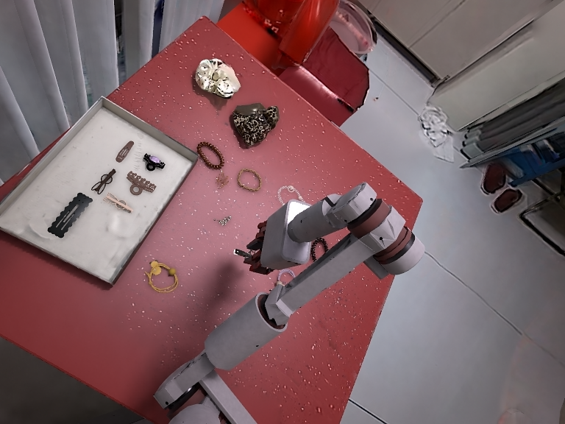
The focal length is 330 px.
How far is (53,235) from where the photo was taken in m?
0.57

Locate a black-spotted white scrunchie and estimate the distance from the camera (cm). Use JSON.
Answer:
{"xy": [221, 80], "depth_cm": 75.0}

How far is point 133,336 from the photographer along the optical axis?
579mm

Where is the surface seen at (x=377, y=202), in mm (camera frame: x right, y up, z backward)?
(97, 10, -339)

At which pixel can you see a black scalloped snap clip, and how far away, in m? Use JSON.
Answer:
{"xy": [79, 196], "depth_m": 0.601}

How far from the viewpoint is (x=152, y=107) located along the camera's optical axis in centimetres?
71.1

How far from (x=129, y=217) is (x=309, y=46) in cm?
89.9

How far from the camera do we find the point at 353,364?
0.73 meters

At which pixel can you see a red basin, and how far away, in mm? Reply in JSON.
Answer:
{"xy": [302, 30], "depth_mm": 1127}

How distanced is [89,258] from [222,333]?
0.33 metres

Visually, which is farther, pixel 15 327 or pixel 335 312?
pixel 335 312

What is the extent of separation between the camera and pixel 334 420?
0.68 metres

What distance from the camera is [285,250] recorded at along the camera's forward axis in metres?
0.44

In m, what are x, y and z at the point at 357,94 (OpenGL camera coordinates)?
(0.311, 0.484, -1.371)

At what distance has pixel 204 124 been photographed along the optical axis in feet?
2.46

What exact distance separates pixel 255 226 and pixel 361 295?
306 millimetres

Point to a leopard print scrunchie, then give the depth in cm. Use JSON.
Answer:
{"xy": [254, 129], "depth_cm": 74.6}

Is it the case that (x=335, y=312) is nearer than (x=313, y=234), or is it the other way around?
(x=313, y=234)

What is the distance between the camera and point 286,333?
692 mm

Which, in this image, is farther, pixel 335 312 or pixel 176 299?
pixel 335 312

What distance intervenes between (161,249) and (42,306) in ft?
0.67
